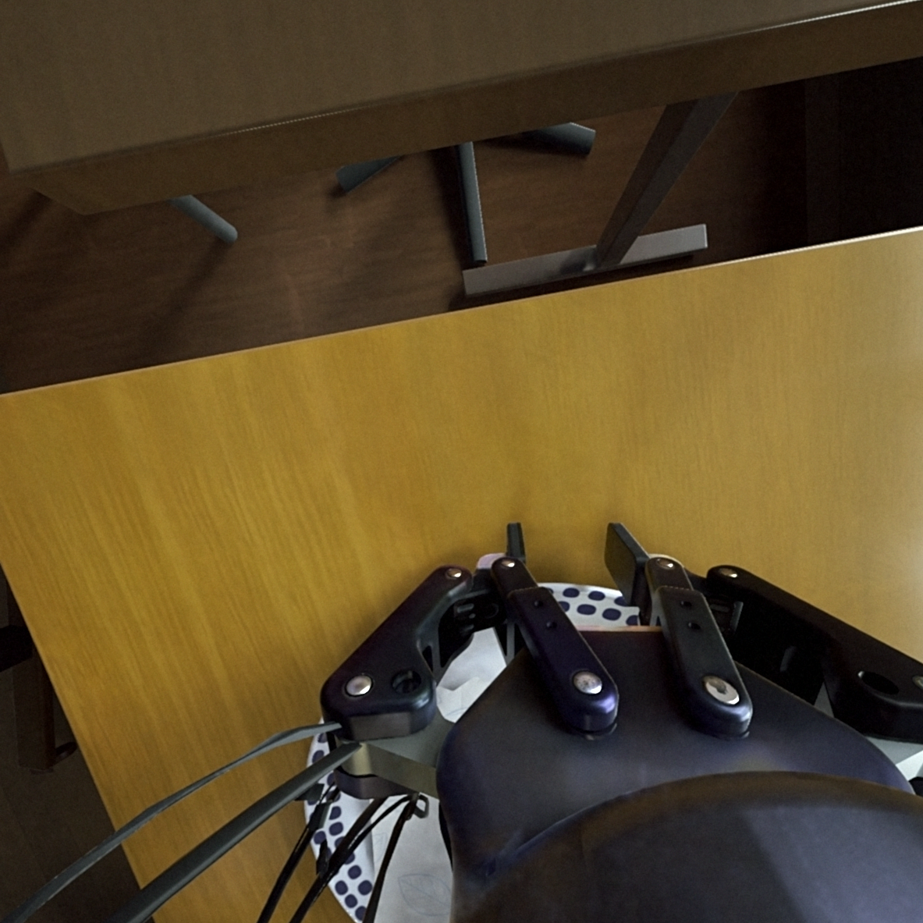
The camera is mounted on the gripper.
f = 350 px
Fingertips to point column 9, row 452, what's the distance in centimetres? -> approx 27.9cm
Give the straight-line distance between point column 168, row 554 and the tool tip. In centimetres, please. -> approx 20.5cm
How far should the hand move laterally to line up with point column 104, row 593 in centimetres? -> 24.2cm left to line up with point column 104, row 593.
How far ahead, along the approach direction, is point column 104, row 593 from the gripper fingers in centimetres? -> Roughly 0.5cm ahead of the tips.
In the wrist cam view, is point column 104, row 593 up or down from where the gripper points, and by how much in centimetres? -> That's 3.5cm down, gripper frame.
